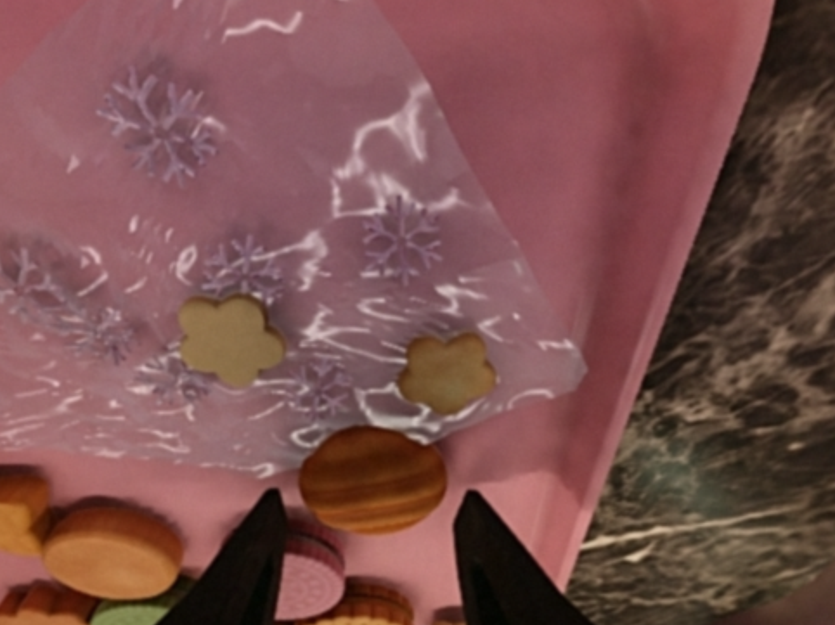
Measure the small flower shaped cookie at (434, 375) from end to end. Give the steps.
Real span ≈ 2.1 cm
Endpoints: (396, 380), (495, 369)
Span in pixels = √((495 − 396)² + (380 − 369)²) = 100 px
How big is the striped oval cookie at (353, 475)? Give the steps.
Real span ≈ 3.9 cm
Endpoints: (303, 462), (443, 500)
Span in pixels = √((443 − 303)² + (500 − 462)²) = 145 px
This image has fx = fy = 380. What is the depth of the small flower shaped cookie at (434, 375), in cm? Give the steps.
Depth = focal length × real span ÷ span in pixels = 380 × 2.1 ÷ 100 = 8.0 cm
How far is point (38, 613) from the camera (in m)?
0.127
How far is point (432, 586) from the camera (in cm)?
14.0
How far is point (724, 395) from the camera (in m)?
0.098
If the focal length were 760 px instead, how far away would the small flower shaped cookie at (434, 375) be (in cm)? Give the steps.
Depth = focal length × real span ÷ span in pixels = 760 × 2.1 ÷ 100 = 16.0 cm
